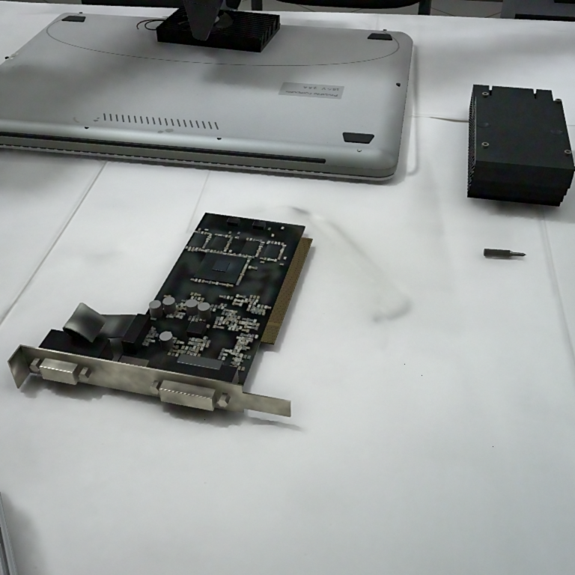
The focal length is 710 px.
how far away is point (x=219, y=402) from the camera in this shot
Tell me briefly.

0.31 m.

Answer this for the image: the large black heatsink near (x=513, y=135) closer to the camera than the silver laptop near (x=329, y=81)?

Yep.

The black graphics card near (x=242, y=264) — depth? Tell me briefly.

The black graphics card near (x=242, y=264) sits about 0.39 m away.

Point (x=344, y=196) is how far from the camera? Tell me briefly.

Somewhere near 0.46 m.

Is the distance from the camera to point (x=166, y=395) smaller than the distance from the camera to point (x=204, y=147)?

Yep.

